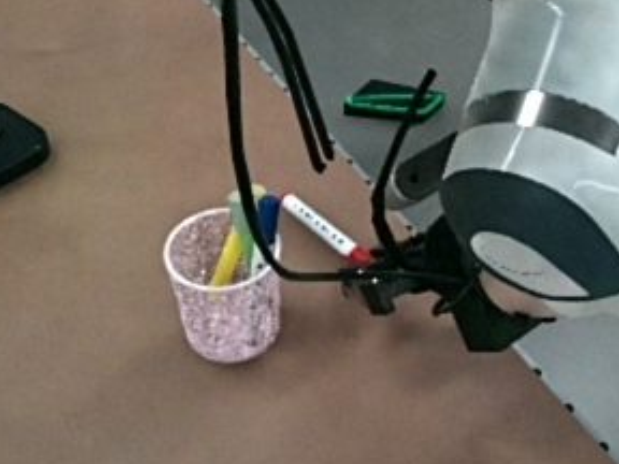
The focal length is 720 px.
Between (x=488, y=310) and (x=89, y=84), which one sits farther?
(x=89, y=84)

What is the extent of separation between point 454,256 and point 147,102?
50.9cm

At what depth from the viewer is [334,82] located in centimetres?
218.6

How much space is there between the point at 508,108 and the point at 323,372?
1.069 feet

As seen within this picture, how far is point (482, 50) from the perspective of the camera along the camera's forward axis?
2318 millimetres

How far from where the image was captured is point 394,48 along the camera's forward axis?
232.7cm

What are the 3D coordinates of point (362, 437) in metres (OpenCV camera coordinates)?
(0.044, 0.158, 0.557)

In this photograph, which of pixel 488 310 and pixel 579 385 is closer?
pixel 488 310

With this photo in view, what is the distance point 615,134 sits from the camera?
328mm

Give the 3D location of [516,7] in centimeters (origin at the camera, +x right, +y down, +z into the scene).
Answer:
(11.0, -11.8, 36.6)

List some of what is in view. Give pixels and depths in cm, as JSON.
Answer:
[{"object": "pink pen holder", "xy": [216, 336], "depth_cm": 58.3}]

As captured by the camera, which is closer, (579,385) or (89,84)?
(89,84)

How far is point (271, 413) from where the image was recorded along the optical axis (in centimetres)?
57.5

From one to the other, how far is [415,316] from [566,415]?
0.498 ft

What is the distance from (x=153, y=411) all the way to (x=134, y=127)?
1.224 feet

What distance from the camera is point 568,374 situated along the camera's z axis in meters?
1.428

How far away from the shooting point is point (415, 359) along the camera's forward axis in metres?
0.605

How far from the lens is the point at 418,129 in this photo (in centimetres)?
201.5
